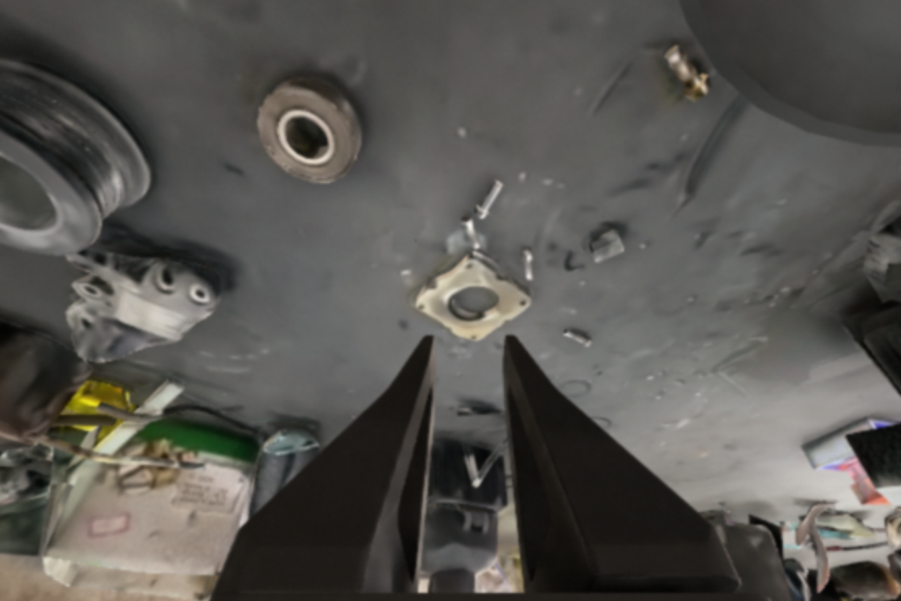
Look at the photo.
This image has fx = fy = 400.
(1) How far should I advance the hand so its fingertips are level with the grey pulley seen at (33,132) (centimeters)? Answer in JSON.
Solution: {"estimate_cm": 4.3}
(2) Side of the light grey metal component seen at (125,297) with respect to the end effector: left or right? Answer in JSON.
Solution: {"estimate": "left"}
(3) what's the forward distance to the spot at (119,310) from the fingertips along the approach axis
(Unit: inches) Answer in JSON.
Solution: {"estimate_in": 2.6}
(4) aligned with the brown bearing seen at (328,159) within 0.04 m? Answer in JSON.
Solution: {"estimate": false}
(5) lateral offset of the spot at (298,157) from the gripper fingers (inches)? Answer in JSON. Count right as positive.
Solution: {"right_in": -2.5}
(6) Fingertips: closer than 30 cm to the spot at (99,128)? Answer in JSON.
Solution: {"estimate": true}
